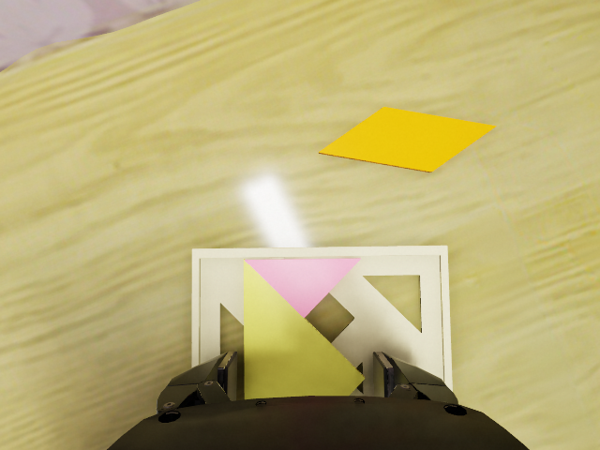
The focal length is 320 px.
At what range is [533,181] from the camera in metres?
0.170

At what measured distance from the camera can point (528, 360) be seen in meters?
0.165

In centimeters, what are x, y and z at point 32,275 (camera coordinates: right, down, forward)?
(-13.9, 2.6, 16.6)

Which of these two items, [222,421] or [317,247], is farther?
[317,247]

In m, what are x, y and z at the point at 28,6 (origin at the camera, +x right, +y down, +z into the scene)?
(-0.126, -0.102, 0.148)

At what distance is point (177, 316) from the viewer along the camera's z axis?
16.6 cm

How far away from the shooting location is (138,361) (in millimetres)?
165

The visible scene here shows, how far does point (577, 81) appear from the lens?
0.172 m

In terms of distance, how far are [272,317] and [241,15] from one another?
16.2cm

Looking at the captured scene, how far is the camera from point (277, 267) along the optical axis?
16.2cm

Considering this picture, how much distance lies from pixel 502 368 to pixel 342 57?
184 mm

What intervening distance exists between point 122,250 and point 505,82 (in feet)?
0.731

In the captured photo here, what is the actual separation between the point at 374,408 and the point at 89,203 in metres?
0.167

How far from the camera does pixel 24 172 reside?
16.9 cm

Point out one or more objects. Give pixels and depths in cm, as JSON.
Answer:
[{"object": "orange parallelogram", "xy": [391, 144], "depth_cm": 16.8}, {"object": "pink small triangle", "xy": [295, 284], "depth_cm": 16.2}, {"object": "tangram board", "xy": [428, 344], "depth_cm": 16.3}, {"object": "yellow triangle", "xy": [297, 350], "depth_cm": 16.0}]

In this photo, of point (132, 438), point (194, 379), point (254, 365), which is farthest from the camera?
point (254, 365)

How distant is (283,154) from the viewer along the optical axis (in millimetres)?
170

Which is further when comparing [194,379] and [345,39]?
[345,39]
